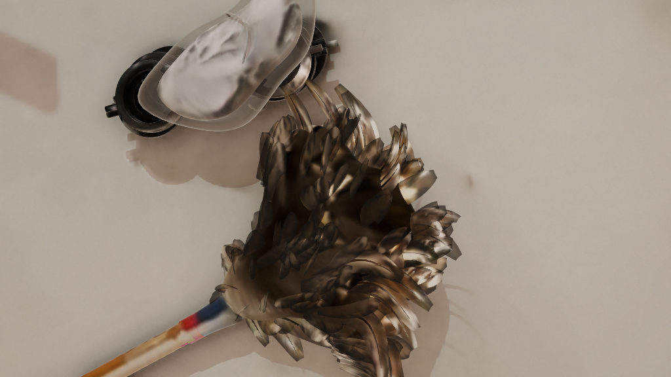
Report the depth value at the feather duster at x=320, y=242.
Estimated at 871mm.
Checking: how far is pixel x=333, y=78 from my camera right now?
953mm from the camera.
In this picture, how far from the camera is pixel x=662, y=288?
About 903mm from the camera.
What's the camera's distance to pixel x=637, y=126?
908mm.
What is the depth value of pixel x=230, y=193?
Somewhere near 967mm.
